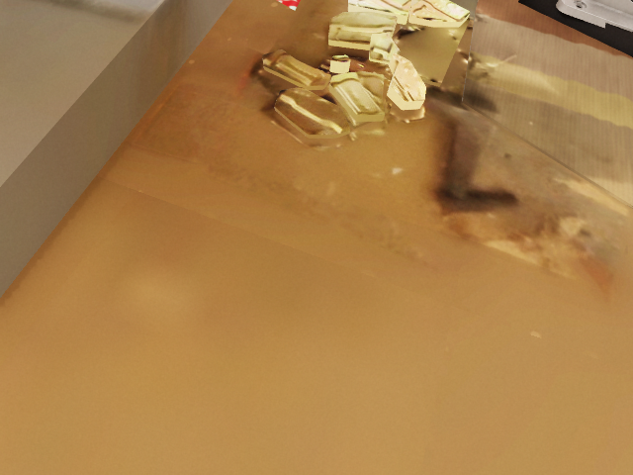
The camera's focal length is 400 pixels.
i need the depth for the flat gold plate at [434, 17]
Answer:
About 490 mm.
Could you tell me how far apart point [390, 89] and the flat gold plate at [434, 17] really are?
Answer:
About 153 mm.
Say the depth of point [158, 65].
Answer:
About 370 mm.
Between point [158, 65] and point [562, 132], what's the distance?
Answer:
About 410 mm.
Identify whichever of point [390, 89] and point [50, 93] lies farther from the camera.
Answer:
Point [390, 89].
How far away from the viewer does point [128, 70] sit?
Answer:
About 333 mm.
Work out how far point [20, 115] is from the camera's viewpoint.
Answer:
About 282 mm.
